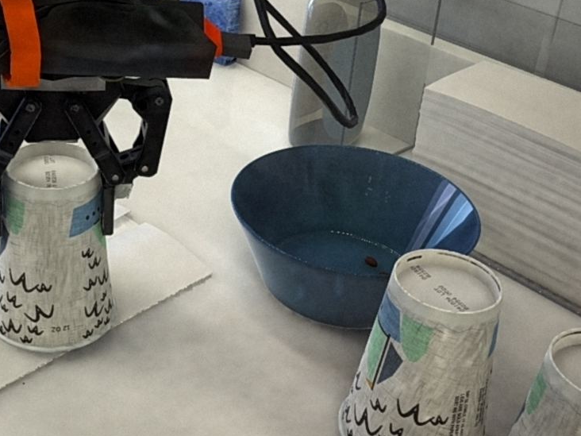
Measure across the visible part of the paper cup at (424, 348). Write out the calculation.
Physical size ≈ 6.8 cm
Endpoints: (368, 341), (493, 357)
Size in the image = √((493 - 368)² + (357 - 341)²) = 126 px
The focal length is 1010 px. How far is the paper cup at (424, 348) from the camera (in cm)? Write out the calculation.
Depth = focal length · physical size / size in the image = 1010 · 6.8 / 126 = 54.5 cm
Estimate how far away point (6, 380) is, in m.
0.622
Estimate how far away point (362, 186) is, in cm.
78.6
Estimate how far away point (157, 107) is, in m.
0.596
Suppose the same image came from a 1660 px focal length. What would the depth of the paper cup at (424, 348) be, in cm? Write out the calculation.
Depth = focal length · physical size / size in the image = 1660 · 6.8 / 126 = 89.6 cm
